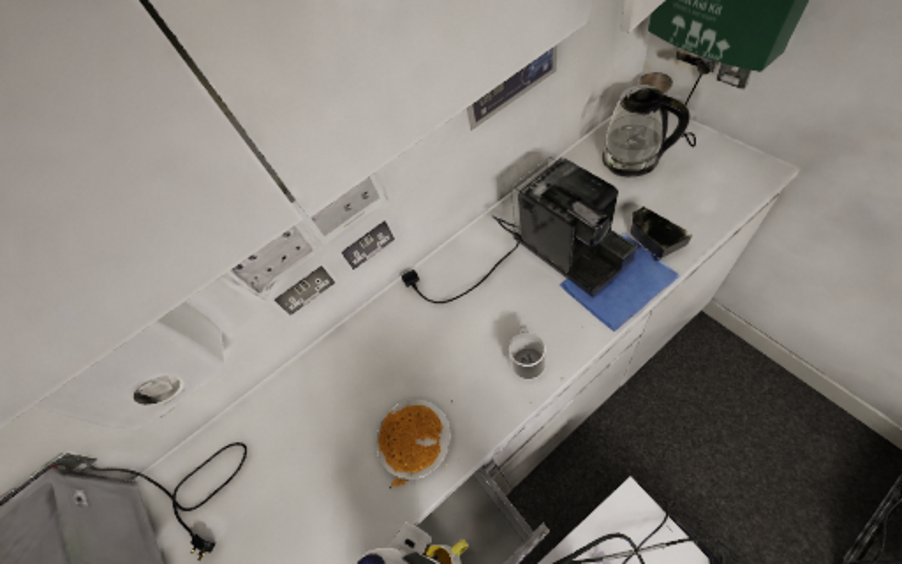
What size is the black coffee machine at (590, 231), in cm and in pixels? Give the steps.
Actual span ≈ 37.0 cm
Opposite edges: (520, 179), (630, 262)
Apparent span = √((630 - 520)² + (262 - 179)²) = 138 px
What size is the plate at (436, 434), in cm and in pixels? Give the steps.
Actual span ≈ 18.5 cm
Opposite edges: (414, 400), (414, 478)
Apparent span = 478 - 400 = 78 px
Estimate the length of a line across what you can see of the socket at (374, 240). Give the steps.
Actual span ≈ 14.7 cm
Opposite edges: (347, 260), (390, 229)
Apparent span = √((390 - 347)² + (260 - 229)²) = 53 px
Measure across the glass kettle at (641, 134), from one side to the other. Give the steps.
Actual span ≈ 20.2 cm
Opposite edges: (611, 119), (669, 148)
Apparent span = √((669 - 611)² + (148 - 119)²) = 65 px
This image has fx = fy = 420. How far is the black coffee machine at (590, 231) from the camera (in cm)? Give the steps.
Depth = focal length × actual span / apparent span = 420 × 37.0 / 138 = 112.6 cm
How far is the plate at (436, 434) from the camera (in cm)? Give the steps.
Depth = focal length × actual span / apparent span = 420 × 18.5 / 78 = 99.6 cm
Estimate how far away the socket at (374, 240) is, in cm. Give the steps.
Depth = focal length × actual span / apparent span = 420 × 14.7 / 53 = 116.5 cm
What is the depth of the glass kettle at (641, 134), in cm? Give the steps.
Depth = focal length × actual span / apparent span = 420 × 20.2 / 65 = 130.5 cm
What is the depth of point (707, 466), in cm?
168.2
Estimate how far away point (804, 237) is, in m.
1.385
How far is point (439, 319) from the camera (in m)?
1.231
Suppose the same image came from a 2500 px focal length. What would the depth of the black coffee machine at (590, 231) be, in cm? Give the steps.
Depth = focal length × actual span / apparent span = 2500 × 37.0 / 138 = 670.3 cm
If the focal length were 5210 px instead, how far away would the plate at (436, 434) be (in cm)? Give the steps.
Depth = focal length × actual span / apparent span = 5210 × 18.5 / 78 = 1235.7 cm
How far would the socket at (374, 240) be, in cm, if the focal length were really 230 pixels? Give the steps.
Depth = focal length × actual span / apparent span = 230 × 14.7 / 53 = 63.8 cm
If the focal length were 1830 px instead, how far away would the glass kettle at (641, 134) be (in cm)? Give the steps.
Depth = focal length × actual span / apparent span = 1830 × 20.2 / 65 = 568.7 cm
